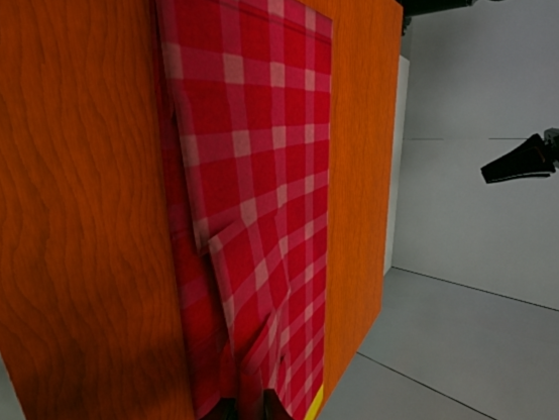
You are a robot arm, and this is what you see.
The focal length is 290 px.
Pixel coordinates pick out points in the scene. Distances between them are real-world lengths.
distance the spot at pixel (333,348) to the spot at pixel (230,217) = 11.1 in.
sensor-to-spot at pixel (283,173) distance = 7.8 in.
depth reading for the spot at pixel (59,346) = 4.3 in.
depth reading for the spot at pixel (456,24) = 27.4 in.
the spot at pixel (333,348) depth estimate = 14.4 in.
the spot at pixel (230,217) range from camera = 6.1 in.
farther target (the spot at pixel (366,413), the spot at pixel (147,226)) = The spot at pixel (366,413).
